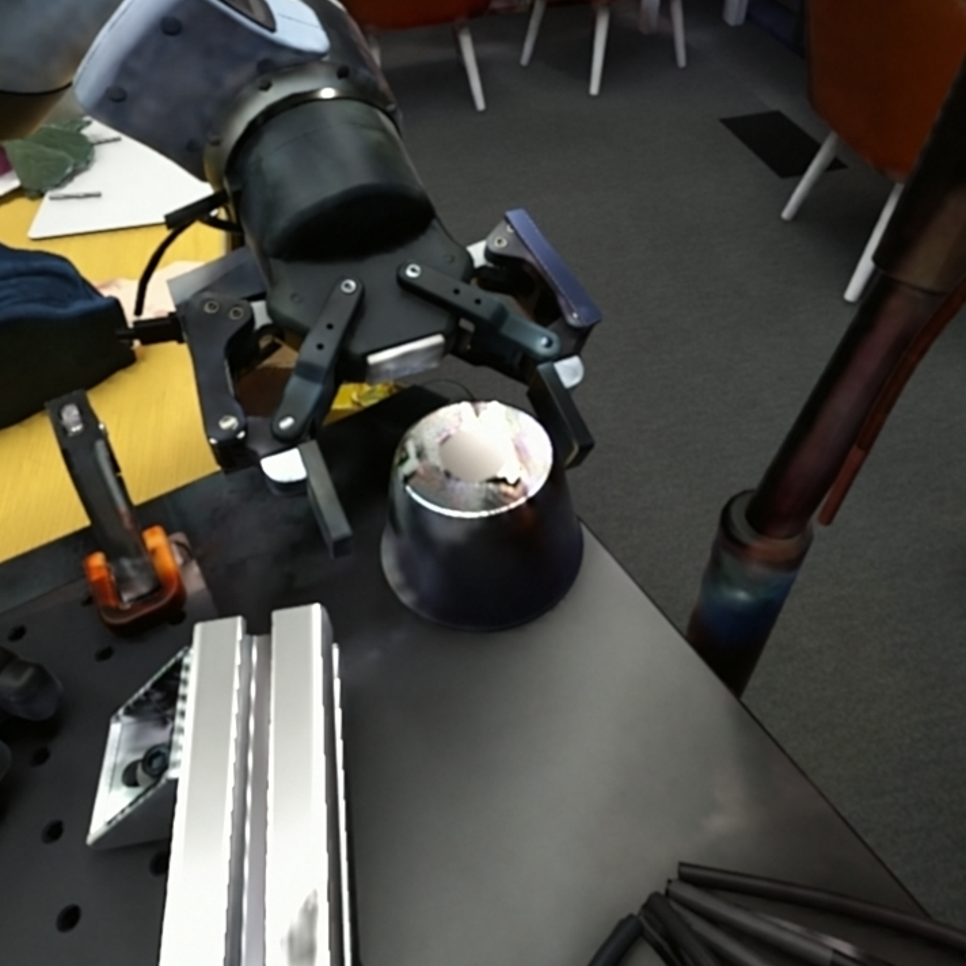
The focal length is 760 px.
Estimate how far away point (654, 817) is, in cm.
22.8
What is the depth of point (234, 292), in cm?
36.5
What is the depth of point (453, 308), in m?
0.286
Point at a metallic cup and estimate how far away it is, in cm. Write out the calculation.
Position in the image: (456, 550)
Edges: (483, 400), (483, 631)
Apparent size = 631 - 400 = 231 px
Actual size ≈ 8.4 cm
Distance = focal length × actual size / apparent size = 760 × 8.4 / 231 = 27.6 cm
